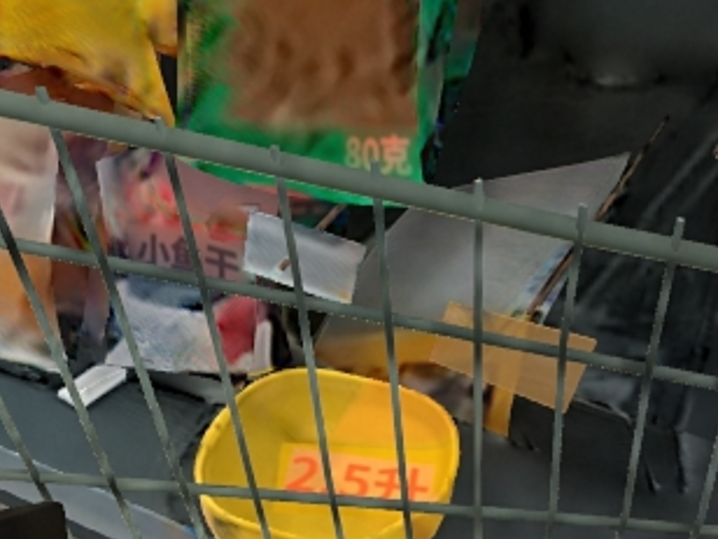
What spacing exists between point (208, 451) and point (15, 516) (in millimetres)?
832

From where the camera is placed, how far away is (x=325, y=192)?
808 millimetres

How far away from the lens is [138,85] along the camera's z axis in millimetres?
849

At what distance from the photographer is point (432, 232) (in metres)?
0.963

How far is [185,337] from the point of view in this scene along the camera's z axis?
3.295 feet

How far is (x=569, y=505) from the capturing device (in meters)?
0.994

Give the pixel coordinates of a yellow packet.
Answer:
(75, 19)

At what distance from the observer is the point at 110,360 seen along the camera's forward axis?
1.093 meters

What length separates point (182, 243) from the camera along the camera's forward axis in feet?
3.085

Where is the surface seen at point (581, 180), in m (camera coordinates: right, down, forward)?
(0.181, -0.071, 0.897)

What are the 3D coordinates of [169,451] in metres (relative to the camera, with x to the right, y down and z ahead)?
(-0.070, 0.067, 0.403)

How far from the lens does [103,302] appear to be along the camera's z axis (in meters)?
1.072
